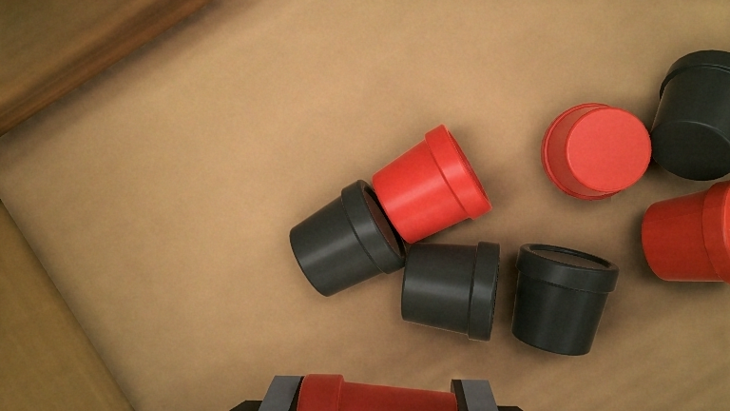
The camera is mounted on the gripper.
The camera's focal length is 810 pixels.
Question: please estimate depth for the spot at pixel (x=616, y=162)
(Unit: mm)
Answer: 229 mm

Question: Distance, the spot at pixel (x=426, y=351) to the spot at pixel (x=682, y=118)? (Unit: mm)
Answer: 106 mm

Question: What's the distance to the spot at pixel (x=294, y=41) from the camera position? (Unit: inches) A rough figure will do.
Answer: 10 in

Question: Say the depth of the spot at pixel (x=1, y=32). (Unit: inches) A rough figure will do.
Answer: 8 in

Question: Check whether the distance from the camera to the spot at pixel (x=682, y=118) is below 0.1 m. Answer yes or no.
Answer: No

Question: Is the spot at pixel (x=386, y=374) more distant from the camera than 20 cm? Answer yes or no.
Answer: Yes

